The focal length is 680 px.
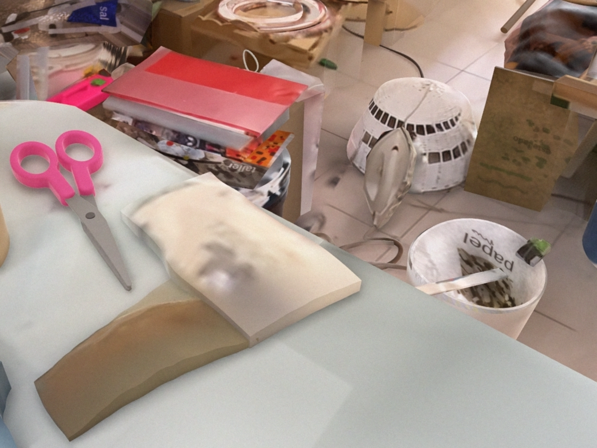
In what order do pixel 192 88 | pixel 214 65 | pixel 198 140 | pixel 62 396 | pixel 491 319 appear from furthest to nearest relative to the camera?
pixel 214 65
pixel 192 88
pixel 198 140
pixel 491 319
pixel 62 396

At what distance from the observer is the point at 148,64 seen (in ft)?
4.805

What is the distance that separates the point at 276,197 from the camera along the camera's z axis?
55.53 inches

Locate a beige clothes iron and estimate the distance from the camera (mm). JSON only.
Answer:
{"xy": [384, 191], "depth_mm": 1680}

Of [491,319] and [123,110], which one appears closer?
[491,319]

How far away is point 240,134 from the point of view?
4.335 ft

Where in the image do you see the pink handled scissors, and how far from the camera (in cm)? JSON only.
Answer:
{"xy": [100, 234], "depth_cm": 40.7}

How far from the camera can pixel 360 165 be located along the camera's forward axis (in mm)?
1889

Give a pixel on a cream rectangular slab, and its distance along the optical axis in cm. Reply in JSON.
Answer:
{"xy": [194, 227], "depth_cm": 39.7}

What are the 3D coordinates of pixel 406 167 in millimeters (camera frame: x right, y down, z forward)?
(262, -138, 1639)

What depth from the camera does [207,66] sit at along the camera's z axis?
1482 mm

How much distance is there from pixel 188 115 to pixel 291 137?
0.725 feet

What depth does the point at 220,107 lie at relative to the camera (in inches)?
52.68

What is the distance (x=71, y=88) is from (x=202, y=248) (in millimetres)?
1558

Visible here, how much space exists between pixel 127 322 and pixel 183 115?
1.014 meters

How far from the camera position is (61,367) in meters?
0.329

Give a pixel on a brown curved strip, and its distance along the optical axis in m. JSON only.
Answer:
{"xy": [86, 391], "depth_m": 0.316}

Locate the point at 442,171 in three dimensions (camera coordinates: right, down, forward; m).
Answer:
(0.385, -0.142, 1.806)

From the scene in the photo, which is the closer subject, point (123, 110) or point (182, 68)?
point (123, 110)

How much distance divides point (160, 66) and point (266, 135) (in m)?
0.302

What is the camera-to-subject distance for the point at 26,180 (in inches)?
17.47
